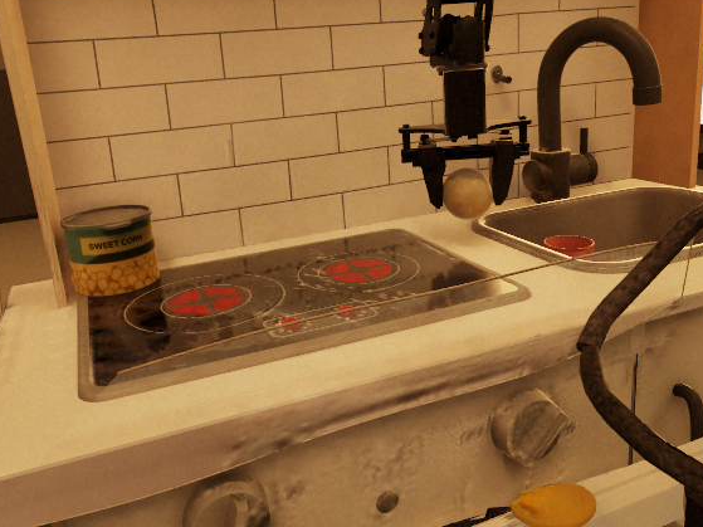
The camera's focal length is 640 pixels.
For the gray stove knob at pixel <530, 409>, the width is 4.1 cm.
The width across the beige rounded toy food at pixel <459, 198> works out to 3.8 cm.
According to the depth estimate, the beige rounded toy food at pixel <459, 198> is 49.2 cm from the camera.
